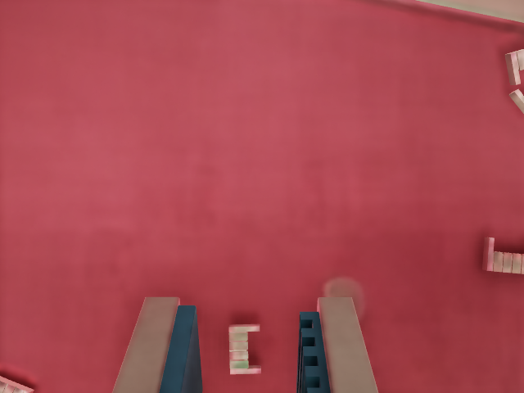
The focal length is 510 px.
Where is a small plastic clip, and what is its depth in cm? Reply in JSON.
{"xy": [238, 344], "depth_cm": 12.3}
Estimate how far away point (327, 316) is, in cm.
8.3
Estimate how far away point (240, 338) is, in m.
0.123
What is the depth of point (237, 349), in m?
0.123
